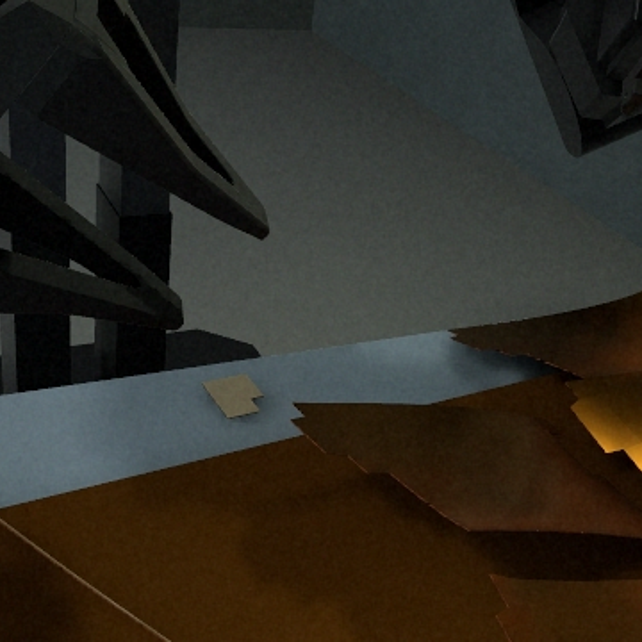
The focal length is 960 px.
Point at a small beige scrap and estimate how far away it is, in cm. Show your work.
Pixel: (236, 393)
Edge pixels: (214, 400), (260, 391)
Apparent span = √((260 − 214)² + (400 − 391)²) = 47 px
Actual span ≈ 1.9 cm
Distance = focal length × actual span ÷ apparent span = 960 × 1.9 ÷ 47 = 38.8 cm
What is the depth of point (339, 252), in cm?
223.0
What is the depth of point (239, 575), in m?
0.297
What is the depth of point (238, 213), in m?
0.243
